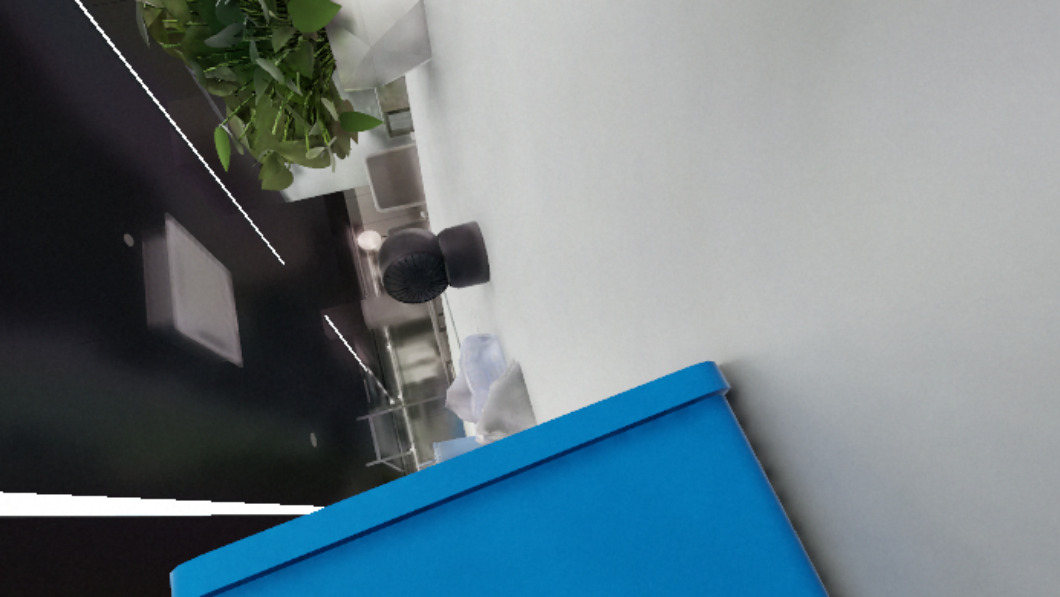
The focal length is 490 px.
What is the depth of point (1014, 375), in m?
0.081
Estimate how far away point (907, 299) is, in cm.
9.6
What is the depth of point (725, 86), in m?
0.130
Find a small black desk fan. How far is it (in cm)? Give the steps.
Pixel: (422, 262)
Opposite edges: (379, 272), (486, 251)
Apparent size = √((486 - 379)² + (272 - 251)²) = 109 px
Physical size ≈ 13.4 cm
Depth = focal length × physical size / apparent size = 490 × 13.4 / 109 = 60.2 cm
